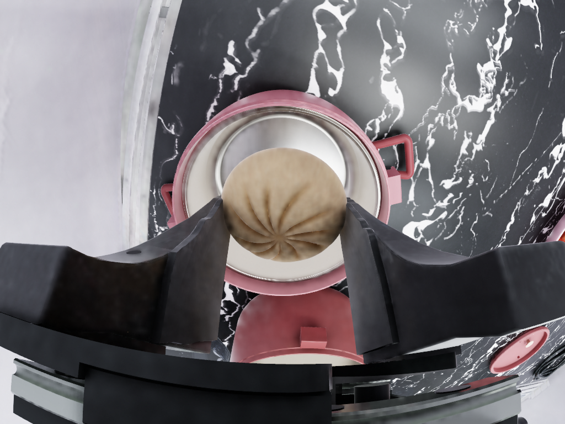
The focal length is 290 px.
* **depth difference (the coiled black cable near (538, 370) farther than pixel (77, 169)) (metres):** 0.255
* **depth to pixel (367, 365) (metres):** 0.069
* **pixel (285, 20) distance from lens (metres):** 0.179
